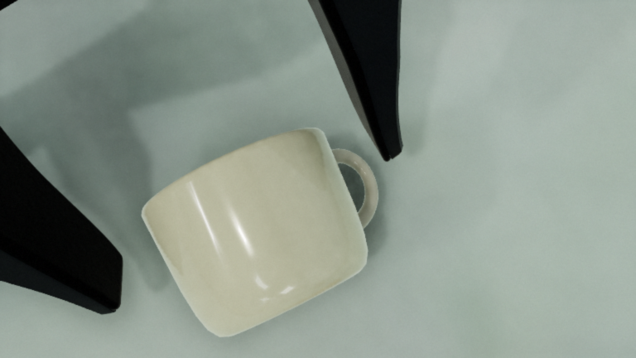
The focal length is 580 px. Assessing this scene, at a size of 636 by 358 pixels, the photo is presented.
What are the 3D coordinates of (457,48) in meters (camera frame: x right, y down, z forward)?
(0.054, -0.050, 0.225)

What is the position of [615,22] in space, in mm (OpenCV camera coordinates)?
(119, -63, 233)

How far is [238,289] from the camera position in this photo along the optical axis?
137 millimetres

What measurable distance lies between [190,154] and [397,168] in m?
0.072

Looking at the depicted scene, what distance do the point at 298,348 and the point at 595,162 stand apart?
0.406 feet

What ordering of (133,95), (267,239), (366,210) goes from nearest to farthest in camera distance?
(267,239)
(366,210)
(133,95)

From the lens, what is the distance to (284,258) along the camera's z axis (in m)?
0.136

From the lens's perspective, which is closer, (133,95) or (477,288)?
(477,288)

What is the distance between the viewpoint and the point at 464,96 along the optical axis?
0.709 feet

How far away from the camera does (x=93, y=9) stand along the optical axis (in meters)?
0.224

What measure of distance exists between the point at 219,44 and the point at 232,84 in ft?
0.062

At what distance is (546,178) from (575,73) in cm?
4.8

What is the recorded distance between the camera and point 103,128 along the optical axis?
0.204 m

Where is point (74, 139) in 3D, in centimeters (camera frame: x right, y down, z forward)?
(-8.5, -1.4, 20.2)

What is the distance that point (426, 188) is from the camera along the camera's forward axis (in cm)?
20.1

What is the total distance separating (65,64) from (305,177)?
122 mm

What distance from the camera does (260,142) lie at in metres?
0.140

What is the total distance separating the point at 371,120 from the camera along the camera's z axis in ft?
0.444

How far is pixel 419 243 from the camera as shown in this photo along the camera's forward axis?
0.193 meters

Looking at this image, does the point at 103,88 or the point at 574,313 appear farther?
the point at 103,88

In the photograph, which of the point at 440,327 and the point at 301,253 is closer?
the point at 301,253

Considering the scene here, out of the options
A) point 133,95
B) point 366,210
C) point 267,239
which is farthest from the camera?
point 133,95

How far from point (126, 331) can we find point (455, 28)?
0.162 metres
